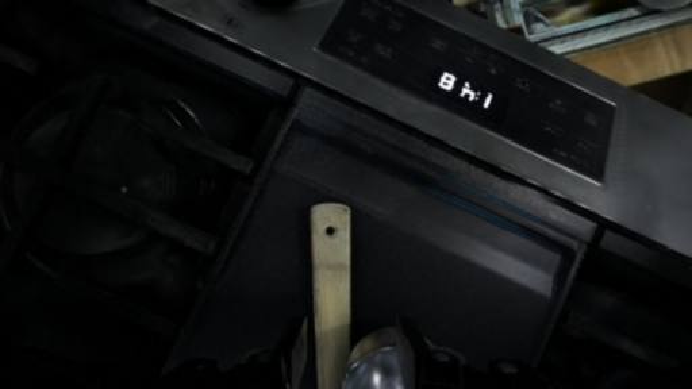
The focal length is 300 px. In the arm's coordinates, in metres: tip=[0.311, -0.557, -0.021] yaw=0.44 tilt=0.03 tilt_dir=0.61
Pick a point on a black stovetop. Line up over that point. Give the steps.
Black stovetop: at (39, 362)
Spot straight below the gripper: (347, 300)
Error right in the picture ≈ -0.200 m
Error up in the picture ≈ -0.041 m
Picture right, in the arm's axes = (cos(yaw), sin(yaw)) = (cos(0.44), sin(0.44)) = (0.905, 0.426)
Picture up, in the arm's axes = (-sin(yaw), cos(yaw)) = (-0.426, 0.905)
Move = error right × picture right + error up × picture up = -0.200 × (0.905, 0.426) + (-0.041) × (-0.426, 0.905) = (-0.164, -0.122) m
Target = tip + move = (0.311, -0.557) + (-0.164, -0.122) = (0.147, -0.679) m
Length of the move = √((-0.164)² + (-0.122)²) = 0.204 m
Lined up before moving (within 0.02 m)? 0.204 ≥ 0.02, so no
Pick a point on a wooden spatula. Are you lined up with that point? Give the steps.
Wooden spatula: at (326, 276)
Spot straight below the gripper: (347, 300)
Error right in the picture ≈ -0.013 m
Error up in the picture ≈ 0.016 m
Picture right, in the arm's axes = (cos(yaw), sin(yaw)) = (cos(0.44), sin(0.44)) = (0.905, 0.426)
Picture up, in the arm's axes = (-sin(yaw), cos(yaw)) = (-0.426, 0.905)
Move = error right × picture right + error up × picture up = -0.013 × (0.905, 0.426) + 0.016 × (-0.426, 0.905) = (-0.019, 0.009) m
Target = tip + move = (0.311, -0.557) + (-0.019, 0.009) = (0.292, -0.548) m
Length of the move = √((-0.019)² + 0.009²) = 0.021 m
Lined up (within 0.02 m)? 0.021 ≥ 0.02, so no
